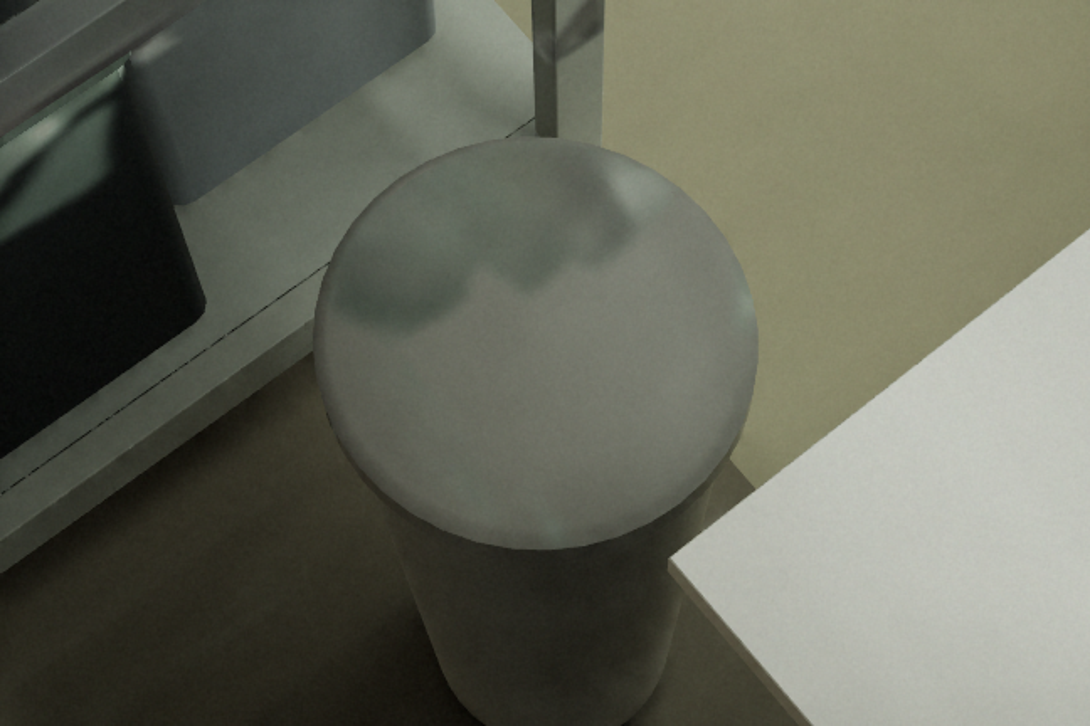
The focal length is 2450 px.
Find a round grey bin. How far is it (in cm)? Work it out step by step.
Pixel: (466, 333)
Endpoints: (314, 359), (711, 492)
Span in the image = sqrt((711 - 314)^2 + (492 - 359)^2) = 419 px
True span: about 24.8 cm
Depth = focal length * true span / span in the image = 2450 * 24.8 / 419 = 145.0 cm
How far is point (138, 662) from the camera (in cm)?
205.2
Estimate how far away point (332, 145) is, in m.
2.06
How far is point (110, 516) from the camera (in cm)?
209.9
